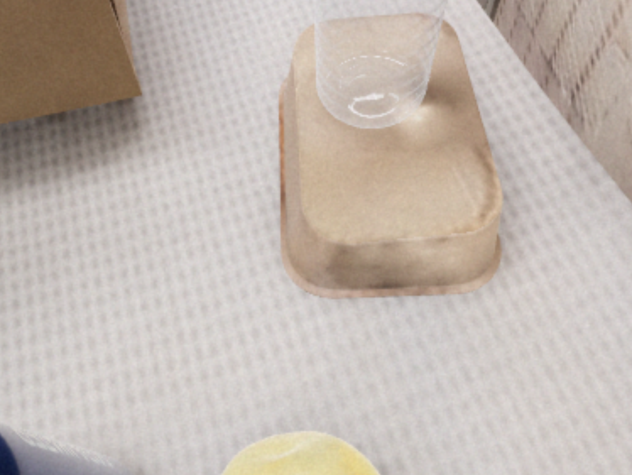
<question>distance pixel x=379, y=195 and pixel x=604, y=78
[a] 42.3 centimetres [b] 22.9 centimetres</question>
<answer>b</answer>
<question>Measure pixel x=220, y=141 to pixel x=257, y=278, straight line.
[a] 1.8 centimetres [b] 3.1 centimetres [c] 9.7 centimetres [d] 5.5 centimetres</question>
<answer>c</answer>
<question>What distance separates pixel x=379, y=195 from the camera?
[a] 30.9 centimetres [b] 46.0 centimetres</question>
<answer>a</answer>
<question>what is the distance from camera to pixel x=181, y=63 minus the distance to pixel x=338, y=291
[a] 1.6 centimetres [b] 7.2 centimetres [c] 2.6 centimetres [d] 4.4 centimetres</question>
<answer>b</answer>
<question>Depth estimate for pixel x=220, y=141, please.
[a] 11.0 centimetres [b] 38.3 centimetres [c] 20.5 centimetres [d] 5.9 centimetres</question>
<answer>b</answer>
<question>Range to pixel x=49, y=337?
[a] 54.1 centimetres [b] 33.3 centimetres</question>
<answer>b</answer>
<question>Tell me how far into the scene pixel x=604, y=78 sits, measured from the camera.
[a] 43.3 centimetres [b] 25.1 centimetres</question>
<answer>a</answer>
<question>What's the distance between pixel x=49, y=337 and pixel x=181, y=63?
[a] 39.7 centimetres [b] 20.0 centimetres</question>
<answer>b</answer>
